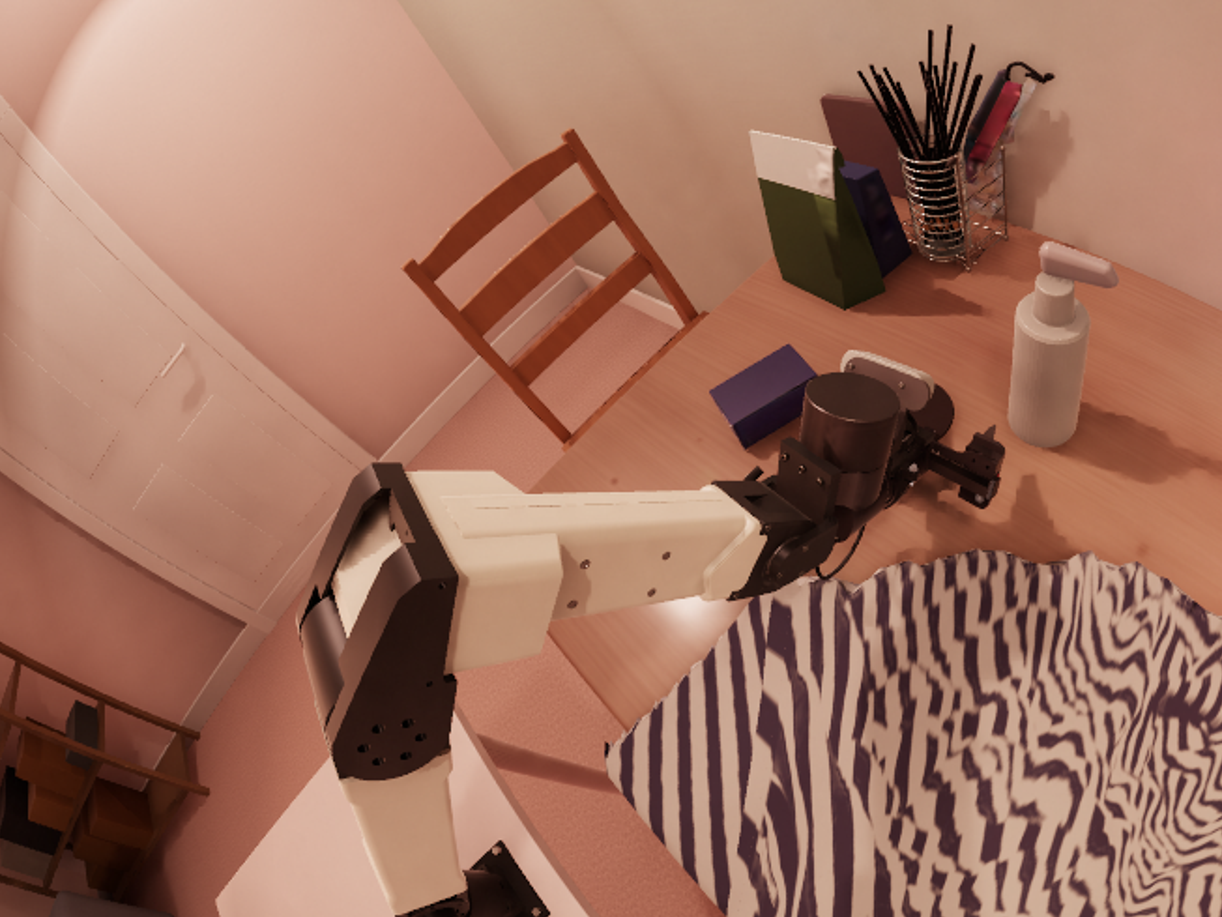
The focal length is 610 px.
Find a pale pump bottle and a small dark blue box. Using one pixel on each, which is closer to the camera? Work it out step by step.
Pale pump bottle: pixel (1041, 403), depth ≈ 47.4 cm
Small dark blue box: pixel (762, 393), depth ≈ 62.3 cm
Comparison: 47.4 < 62.3
Closer: pale pump bottle
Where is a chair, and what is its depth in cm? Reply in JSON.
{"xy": [493, 304], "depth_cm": 104.6}
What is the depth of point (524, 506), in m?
0.27
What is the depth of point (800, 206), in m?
0.63
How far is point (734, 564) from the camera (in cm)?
34.8
